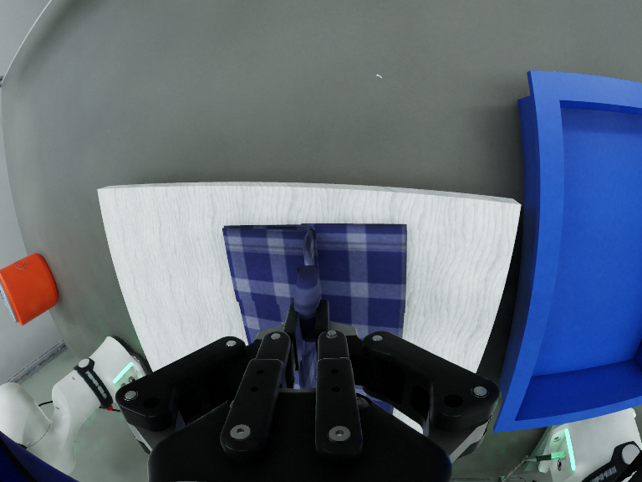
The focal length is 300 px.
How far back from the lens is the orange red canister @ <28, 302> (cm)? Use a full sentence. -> The camera sees the orange red canister @ <28, 302> at a depth of 58.9cm.
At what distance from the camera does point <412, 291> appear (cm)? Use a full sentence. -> In this image, the depth of point <412, 291> is roughly 22.3cm.
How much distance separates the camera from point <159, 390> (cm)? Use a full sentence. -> The camera is separated from point <159, 390> by 8.1cm.
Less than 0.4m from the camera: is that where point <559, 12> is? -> yep
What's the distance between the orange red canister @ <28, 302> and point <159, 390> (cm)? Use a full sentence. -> A string stretched from the orange red canister @ <28, 302> to point <159, 390> would measure 101.5cm.
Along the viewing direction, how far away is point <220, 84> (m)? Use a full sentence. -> The camera is separated from point <220, 84> by 0.310m.
